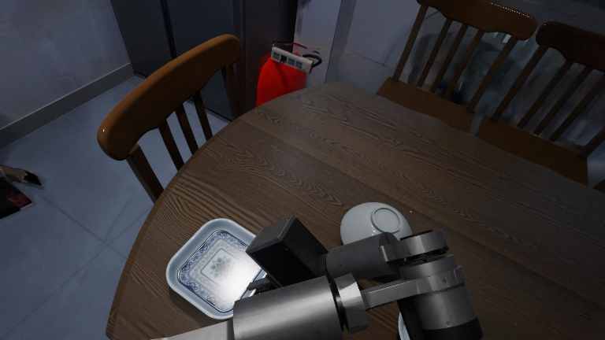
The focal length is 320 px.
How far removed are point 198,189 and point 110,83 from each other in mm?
1641

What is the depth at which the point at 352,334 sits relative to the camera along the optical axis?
0.528 m

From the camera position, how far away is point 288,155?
766 millimetres

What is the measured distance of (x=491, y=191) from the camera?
2.525ft

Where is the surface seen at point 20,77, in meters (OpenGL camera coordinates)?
(-1.325, 0.435, -1.494)

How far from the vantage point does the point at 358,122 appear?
2.870ft

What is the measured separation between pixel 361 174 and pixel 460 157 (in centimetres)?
28.9

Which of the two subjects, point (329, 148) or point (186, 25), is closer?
point (329, 148)

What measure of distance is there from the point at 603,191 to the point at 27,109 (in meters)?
2.870

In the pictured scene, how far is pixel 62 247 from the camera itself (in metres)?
1.286

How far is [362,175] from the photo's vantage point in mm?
754

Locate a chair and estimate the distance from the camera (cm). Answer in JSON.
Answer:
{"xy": [416, 97], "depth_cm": 144.6}

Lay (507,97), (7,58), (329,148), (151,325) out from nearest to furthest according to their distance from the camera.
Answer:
(151,325) < (329,148) < (507,97) < (7,58)

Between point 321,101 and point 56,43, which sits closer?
point 321,101

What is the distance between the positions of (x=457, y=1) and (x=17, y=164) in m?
2.081

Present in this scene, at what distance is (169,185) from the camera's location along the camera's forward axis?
2.204ft

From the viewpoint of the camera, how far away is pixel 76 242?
1307mm

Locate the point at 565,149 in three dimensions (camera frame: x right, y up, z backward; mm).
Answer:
(1105, 84, -1335)
